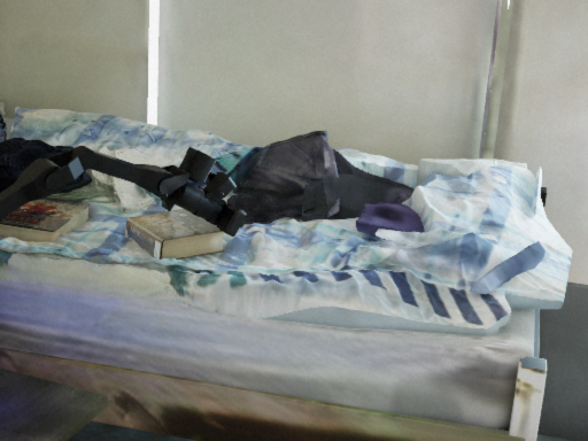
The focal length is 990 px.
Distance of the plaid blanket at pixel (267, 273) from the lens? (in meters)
2.17 meters.
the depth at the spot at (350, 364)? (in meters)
2.07 meters.
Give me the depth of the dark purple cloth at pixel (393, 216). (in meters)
2.50 meters.
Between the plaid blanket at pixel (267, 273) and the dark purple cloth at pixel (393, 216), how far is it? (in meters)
0.47 meters.
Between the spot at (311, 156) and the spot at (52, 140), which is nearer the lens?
The spot at (311, 156).
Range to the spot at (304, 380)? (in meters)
2.10 meters.
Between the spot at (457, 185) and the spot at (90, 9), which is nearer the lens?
The spot at (457, 185).
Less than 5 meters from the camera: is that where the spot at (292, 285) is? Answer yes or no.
Yes.
